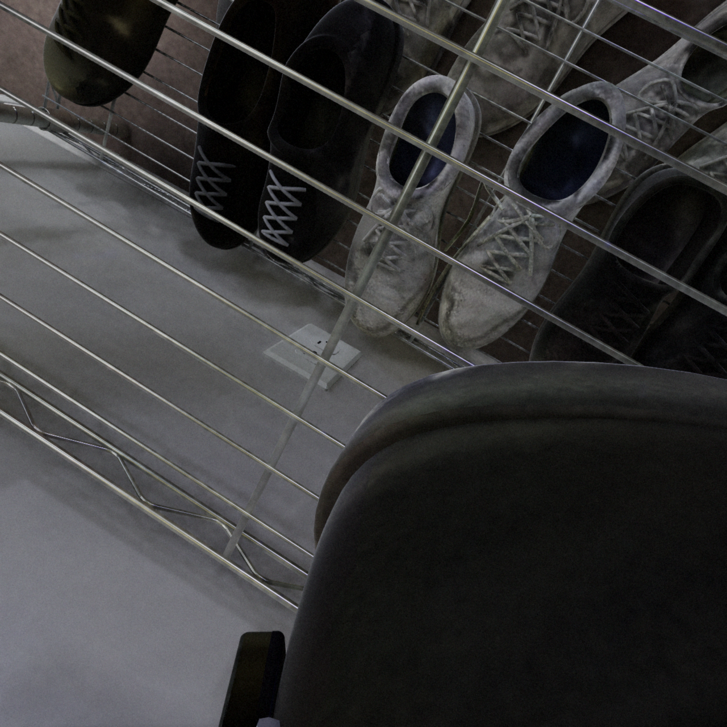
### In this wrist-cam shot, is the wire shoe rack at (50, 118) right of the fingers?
No.

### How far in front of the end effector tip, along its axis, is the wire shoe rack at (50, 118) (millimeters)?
171 mm.

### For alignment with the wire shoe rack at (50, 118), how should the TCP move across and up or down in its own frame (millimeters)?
Left by 121 mm, up by 107 mm.

